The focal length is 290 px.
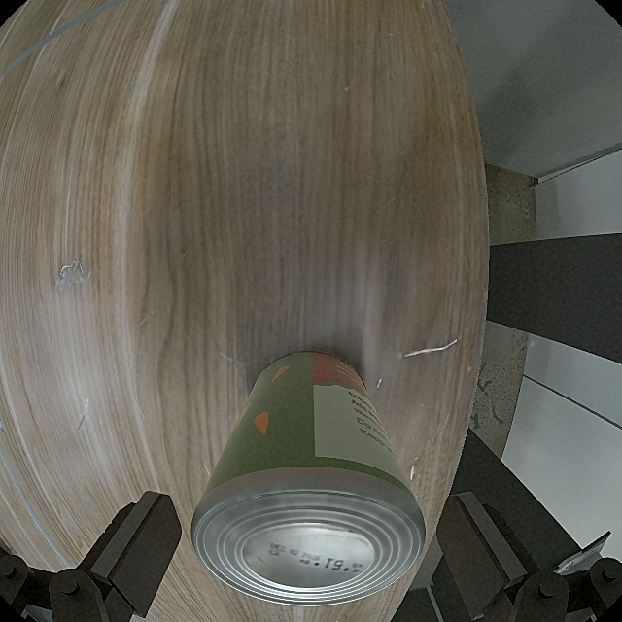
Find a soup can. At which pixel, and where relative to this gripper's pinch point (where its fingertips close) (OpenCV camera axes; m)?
(299, 473), offset (-0.002, -0.030, -0.022)

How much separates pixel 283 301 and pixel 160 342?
0.250ft

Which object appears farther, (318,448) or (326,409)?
(326,409)

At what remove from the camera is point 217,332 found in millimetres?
151

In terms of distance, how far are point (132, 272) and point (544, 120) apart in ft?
3.37

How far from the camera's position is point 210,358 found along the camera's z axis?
153 mm

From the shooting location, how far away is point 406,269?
0.15 meters

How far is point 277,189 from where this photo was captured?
0.14 m

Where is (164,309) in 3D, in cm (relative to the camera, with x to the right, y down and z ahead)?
(-8.3, -0.1, 15.0)

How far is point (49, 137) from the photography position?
0.432ft

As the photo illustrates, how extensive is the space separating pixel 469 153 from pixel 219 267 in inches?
6.33

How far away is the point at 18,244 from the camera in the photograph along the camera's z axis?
143 mm

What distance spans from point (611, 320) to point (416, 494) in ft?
0.94

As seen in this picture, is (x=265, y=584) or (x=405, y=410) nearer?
(x=265, y=584)

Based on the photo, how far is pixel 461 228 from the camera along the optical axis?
14.4 centimetres

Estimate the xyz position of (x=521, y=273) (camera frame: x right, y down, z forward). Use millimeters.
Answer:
(332, -59, 372)

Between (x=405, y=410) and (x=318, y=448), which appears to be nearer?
(x=318, y=448)

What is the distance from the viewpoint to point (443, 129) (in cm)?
13.6
